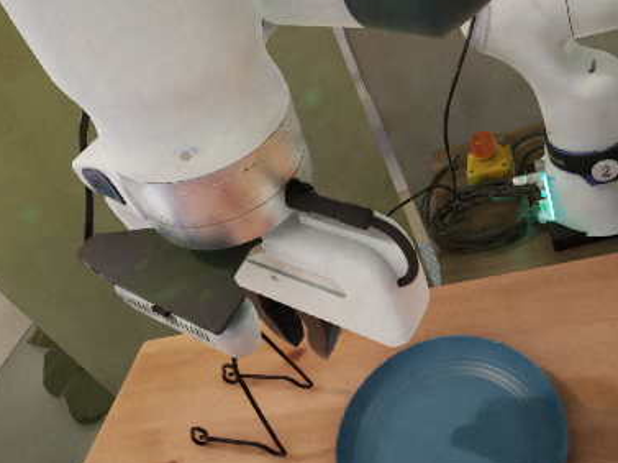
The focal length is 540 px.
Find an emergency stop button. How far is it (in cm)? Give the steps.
Location: (484, 163)
Endpoints: (484, 131), (492, 180)
Apparent size = √((492 - 484)² + (180 - 131)²) = 50 px
Physical size ≈ 8.3 cm
Distance from the camera = focal length × physical size / apparent size = 540 × 8.3 / 50 = 89.6 cm
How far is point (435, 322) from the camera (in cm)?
57.7
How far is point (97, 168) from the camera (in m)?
0.27
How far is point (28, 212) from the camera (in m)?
1.05
